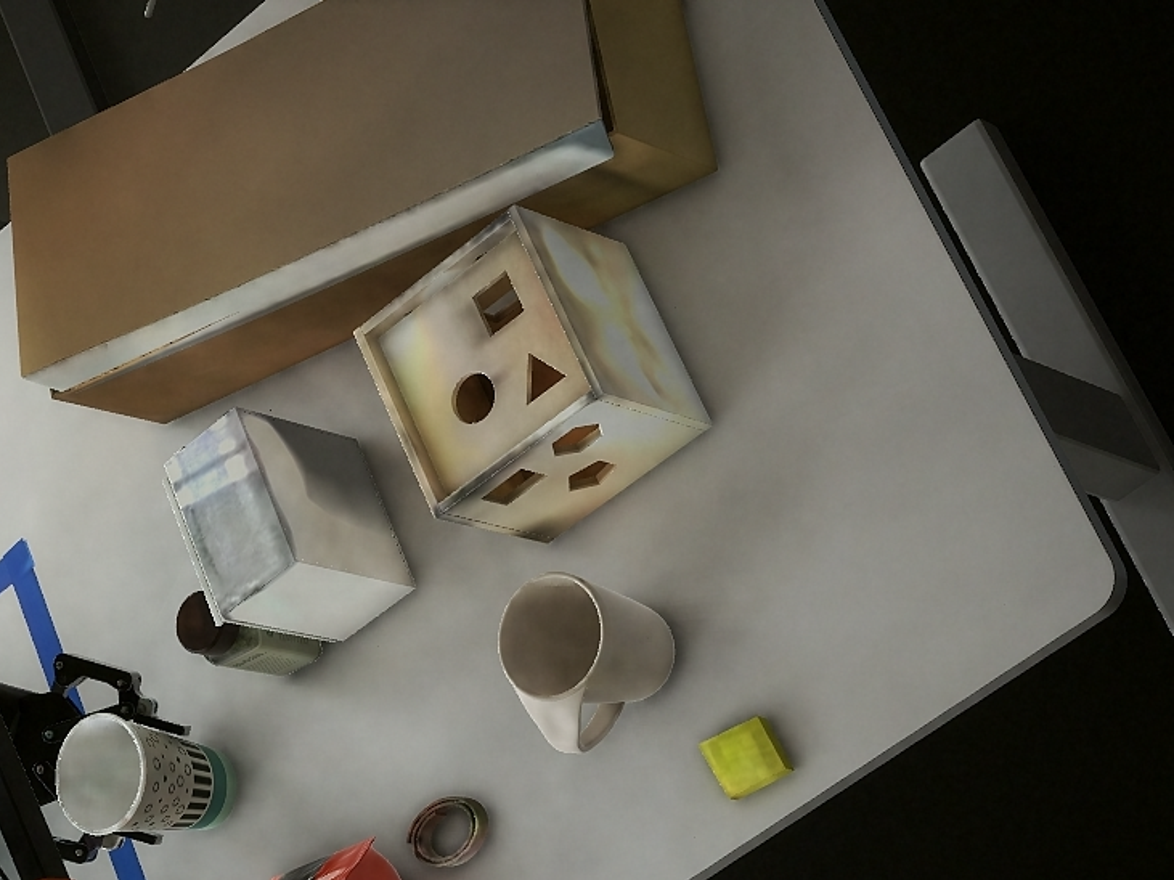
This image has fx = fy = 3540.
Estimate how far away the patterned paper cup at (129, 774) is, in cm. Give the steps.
Actual span ≈ 13.2 cm
Edge pixels: (56, 774), (235, 774)
Apparent span = 235 - 56 = 179 px
Depth = focal length × actual span / apparent span = 3540 × 13.2 / 179 = 261.1 cm
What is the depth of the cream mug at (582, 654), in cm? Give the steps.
Actual span ≈ 10.5 cm
Edge pixels: (521, 586), (626, 703)
Apparent span = √((626 - 521)² + (703 - 586)²) = 157 px
Depth = focal length × actual span / apparent span = 3540 × 10.5 / 157 = 236.8 cm
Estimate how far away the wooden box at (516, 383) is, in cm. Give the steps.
Actual span ≈ 20.1 cm
Edge pixels: (409, 461), (647, 290)
Apparent span = √((647 - 409)² + (461 - 290)²) = 293 px
Depth = focal length × actual span / apparent span = 3540 × 20.1 / 293 = 242.8 cm
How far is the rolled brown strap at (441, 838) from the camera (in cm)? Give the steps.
Actual span ≈ 5.8 cm
Edge pixels: (420, 860), (478, 802)
Apparent span = √((478 - 420)² + (860 - 802)²) = 82 px
Depth = focal length × actual span / apparent span = 3540 × 5.8 / 82 = 250.4 cm
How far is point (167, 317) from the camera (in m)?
2.44
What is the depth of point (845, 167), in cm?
229.0
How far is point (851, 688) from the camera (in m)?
2.23
